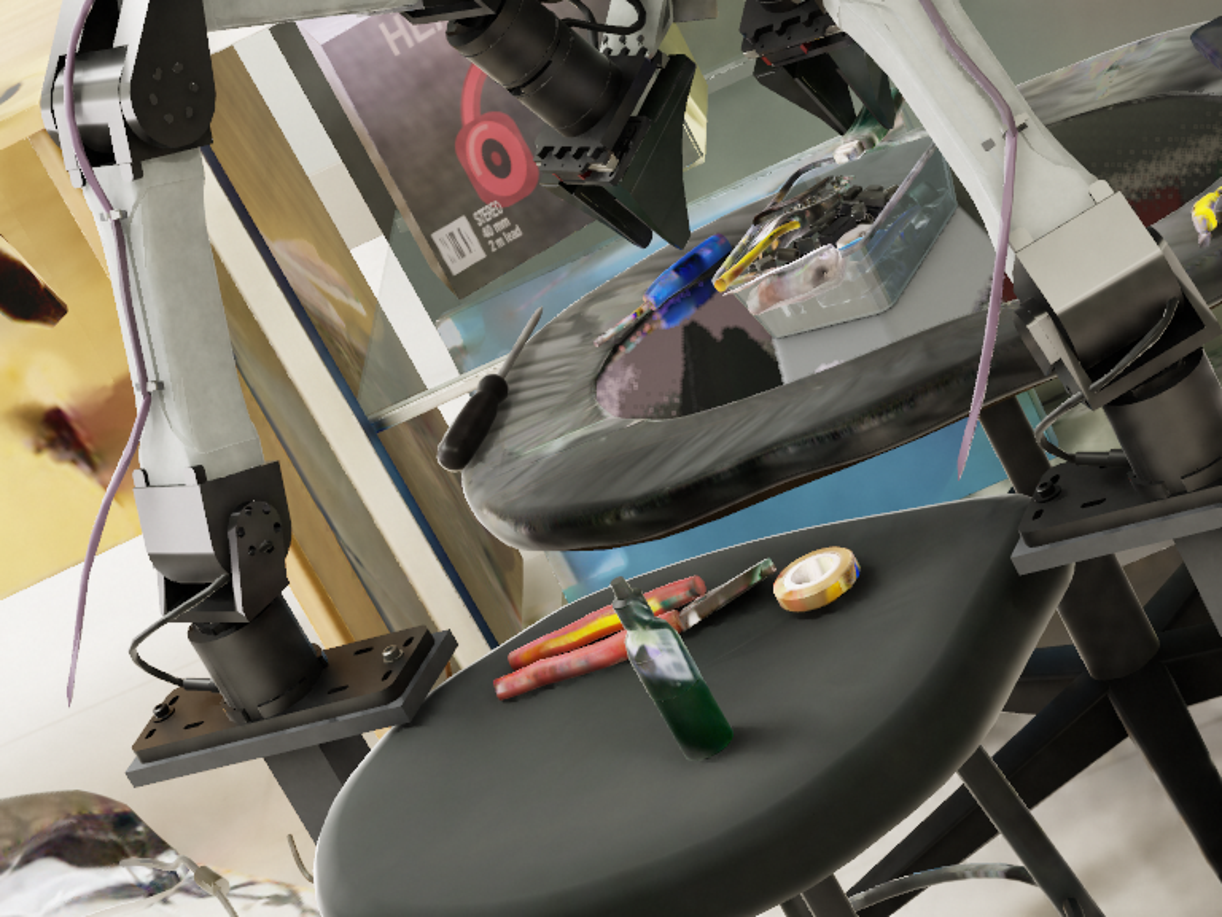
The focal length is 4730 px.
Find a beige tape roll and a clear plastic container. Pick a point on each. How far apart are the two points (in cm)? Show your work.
Beige tape roll: pixel (817, 573), depth: about 272.0 cm
Clear plastic container: pixel (809, 280), depth: about 287.4 cm
Difference across the image: about 17.4 cm
Depth difference = 287.4 - 272.0 = 15.4 cm
Distance = sqrt(difference across the image^2 + depth difference^2) = sqrt(17.4^2 + 15.4^2) = 23.2 cm
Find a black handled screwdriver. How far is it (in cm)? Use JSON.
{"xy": [457, 449], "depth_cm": 300.0}
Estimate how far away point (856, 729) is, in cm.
253.8
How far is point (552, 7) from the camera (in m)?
3.34
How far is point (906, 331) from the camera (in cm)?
286.7
